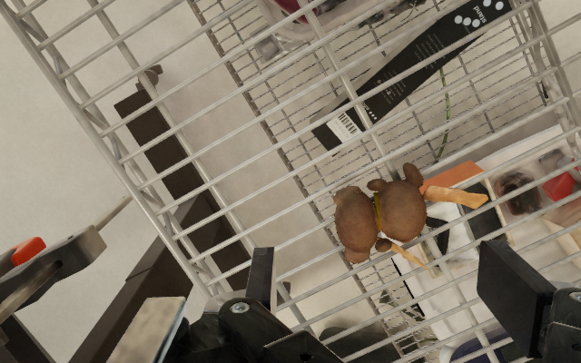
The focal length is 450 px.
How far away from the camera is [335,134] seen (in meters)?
0.749

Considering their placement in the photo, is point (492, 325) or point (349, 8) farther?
point (492, 325)

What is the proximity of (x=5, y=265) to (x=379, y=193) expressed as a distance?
1.118 feet

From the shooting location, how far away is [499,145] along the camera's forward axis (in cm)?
77.1

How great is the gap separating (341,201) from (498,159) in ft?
1.744

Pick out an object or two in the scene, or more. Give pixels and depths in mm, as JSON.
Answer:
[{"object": "brown plush toy", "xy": [363, 219], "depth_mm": 259}]

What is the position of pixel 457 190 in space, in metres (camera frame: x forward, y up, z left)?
(0.276, -0.005, -0.103)

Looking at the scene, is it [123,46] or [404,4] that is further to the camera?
[404,4]

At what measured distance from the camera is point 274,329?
0.106 meters

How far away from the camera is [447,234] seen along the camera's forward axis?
0.672m

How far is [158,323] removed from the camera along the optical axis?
10.4 cm

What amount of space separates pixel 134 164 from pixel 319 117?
20.41 inches

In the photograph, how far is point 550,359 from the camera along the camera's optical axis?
0.087 m

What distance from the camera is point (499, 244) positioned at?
0.153m

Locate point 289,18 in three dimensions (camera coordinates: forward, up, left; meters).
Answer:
(0.253, 0.092, 0.001)

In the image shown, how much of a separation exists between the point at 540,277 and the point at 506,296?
0.013m

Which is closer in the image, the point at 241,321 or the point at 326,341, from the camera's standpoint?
the point at 241,321

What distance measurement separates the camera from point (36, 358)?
0.296 metres
